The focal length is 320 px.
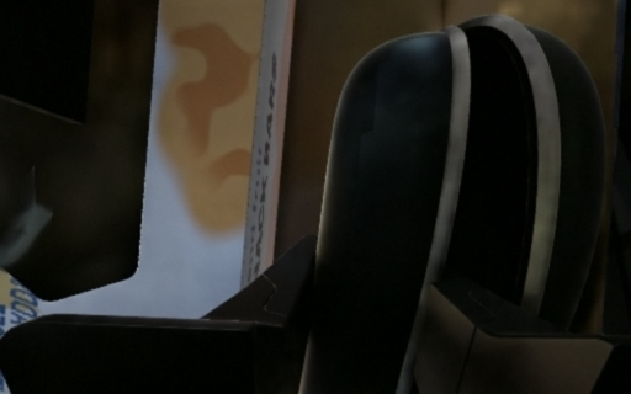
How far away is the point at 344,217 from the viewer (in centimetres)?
7.7

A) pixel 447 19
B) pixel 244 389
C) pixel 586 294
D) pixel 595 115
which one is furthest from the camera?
pixel 447 19

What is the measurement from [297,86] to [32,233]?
0.489ft

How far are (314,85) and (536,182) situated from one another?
0.505 ft

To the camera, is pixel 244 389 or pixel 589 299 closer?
pixel 244 389

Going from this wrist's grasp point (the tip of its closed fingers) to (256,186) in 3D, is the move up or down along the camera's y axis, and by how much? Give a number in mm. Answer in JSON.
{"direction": "up", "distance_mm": 22}

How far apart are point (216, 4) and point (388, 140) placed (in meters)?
0.070

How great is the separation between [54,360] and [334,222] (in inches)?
2.23

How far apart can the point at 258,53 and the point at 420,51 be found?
49 mm

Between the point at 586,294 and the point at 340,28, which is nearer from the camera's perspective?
the point at 586,294

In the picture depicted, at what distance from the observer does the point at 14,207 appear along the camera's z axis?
11.3 centimetres

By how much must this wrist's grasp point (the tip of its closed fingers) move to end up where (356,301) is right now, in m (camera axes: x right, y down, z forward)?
(0.000, 0.008, -0.030)

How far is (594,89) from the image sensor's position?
7.5 centimetres

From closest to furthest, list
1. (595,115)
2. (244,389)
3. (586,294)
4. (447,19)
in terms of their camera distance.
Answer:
(244,389) < (595,115) < (586,294) < (447,19)

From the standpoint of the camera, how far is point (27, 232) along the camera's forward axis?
0.359 feet

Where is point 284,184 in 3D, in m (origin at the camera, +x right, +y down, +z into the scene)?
(-0.020, -0.008, 0.201)

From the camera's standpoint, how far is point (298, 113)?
20.0cm

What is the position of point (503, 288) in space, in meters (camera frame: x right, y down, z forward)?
(0.069, 0.034, 0.117)

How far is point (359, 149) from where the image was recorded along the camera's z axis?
0.074 metres

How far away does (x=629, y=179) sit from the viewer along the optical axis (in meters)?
0.157

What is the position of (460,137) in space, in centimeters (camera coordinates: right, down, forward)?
(3.1, -1.3, 6.7)

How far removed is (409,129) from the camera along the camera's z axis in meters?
0.070

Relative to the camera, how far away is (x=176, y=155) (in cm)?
9.7

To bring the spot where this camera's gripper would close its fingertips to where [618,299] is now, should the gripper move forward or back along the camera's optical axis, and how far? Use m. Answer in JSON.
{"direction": "forward", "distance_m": 0.065}

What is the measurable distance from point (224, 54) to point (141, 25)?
0.035 m

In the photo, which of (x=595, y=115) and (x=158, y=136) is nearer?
(x=595, y=115)

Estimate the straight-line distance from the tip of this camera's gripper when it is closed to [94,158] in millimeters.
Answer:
93
